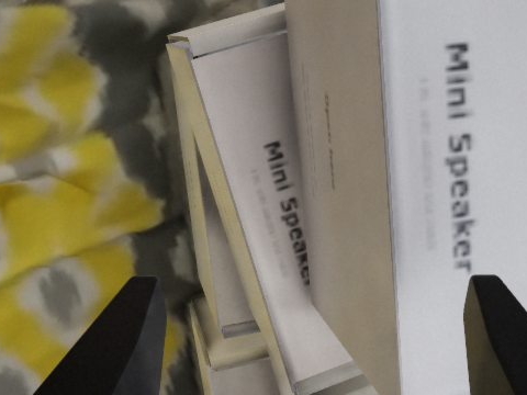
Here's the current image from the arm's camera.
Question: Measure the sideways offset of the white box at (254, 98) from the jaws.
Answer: 21 millimeters left

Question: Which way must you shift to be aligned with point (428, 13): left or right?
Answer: right

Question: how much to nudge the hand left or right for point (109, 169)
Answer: 110 millimeters left

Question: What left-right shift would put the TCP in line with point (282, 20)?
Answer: 11 millimeters left

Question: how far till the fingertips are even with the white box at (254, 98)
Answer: about 121 millimeters

